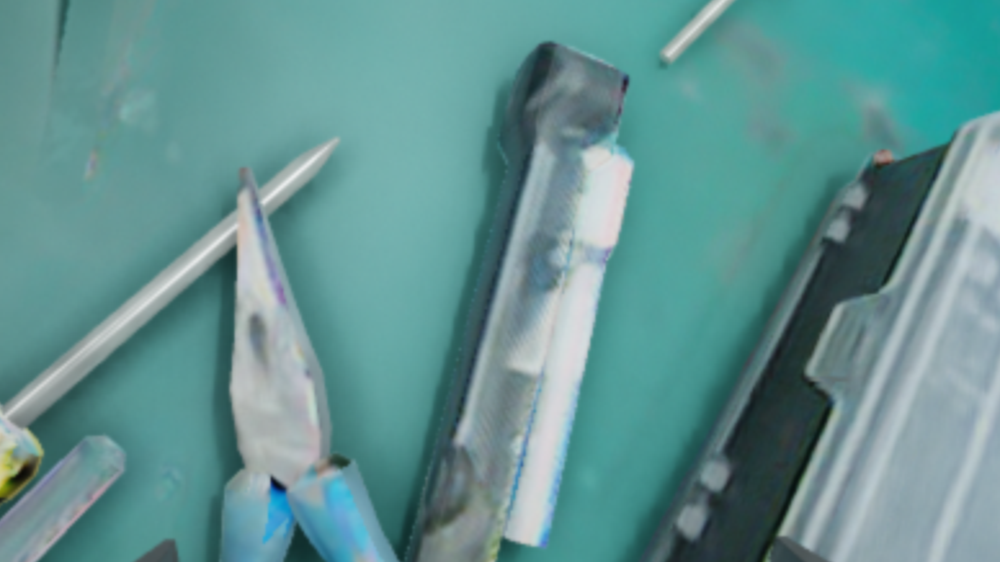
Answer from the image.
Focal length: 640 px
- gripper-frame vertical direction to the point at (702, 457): down
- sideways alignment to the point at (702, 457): 2.7 in right
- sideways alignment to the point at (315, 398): 1.2 in left
